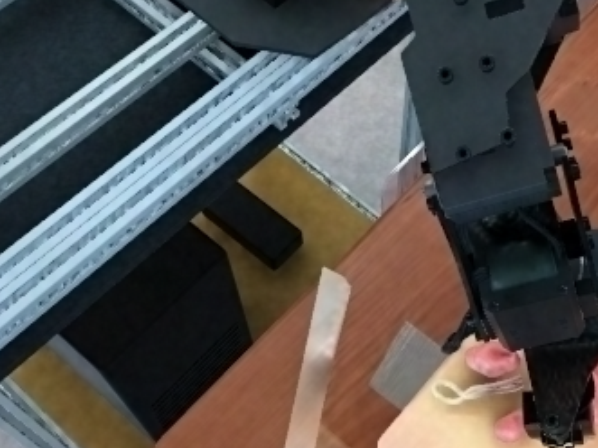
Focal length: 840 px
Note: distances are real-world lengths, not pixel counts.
### How much distance lies between the spot at pixel (485, 85) and the spot at pixel (324, 44), point to point?
0.388 metres

### How far does the camera sit from the spot at pixel (324, 44)?
0.615 metres

### From where this photo was taken, how far away is the spot at pixel (577, 154)?
0.597 metres

### What distance separates the spot at pixel (553, 371) from the camera?
0.322 metres

### depth from camera for the spot at pixel (85, 64)
0.675 metres

### How far is the spot at pixel (349, 439) from where the picture was taken?
0.507 metres

### The spot at pixel (503, 47) is how far from the camera?
0.238 metres

### From the camera, how far is the spot at pixel (485, 85)?
0.239 metres

